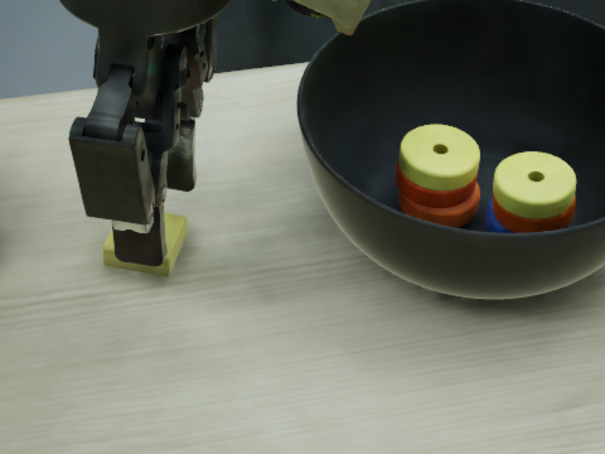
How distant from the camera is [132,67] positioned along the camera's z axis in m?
0.775

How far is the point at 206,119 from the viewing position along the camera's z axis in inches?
37.88

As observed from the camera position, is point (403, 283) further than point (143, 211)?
Yes

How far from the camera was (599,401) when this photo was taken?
2.719ft

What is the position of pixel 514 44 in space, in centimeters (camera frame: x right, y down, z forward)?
(10.1, -8.7, 93.9)

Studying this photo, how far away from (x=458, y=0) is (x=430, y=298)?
15.1 centimetres

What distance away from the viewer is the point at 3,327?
0.852 metres

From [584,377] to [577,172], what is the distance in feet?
0.418

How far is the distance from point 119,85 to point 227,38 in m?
0.459

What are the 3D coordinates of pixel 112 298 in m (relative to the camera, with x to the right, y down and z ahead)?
(-0.083, 0.031, 0.867)

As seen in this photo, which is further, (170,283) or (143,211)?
(170,283)

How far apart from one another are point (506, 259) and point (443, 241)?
0.028 meters

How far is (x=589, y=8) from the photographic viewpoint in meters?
1.240

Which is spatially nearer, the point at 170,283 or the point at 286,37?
the point at 170,283

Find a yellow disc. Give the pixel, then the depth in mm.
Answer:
(441, 155), 890 mm

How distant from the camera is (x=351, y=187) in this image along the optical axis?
82.4 cm

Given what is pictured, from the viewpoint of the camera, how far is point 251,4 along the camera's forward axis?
1.213 meters

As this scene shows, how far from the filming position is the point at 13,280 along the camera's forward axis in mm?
873

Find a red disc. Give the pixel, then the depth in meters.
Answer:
(454, 196), 0.890 meters
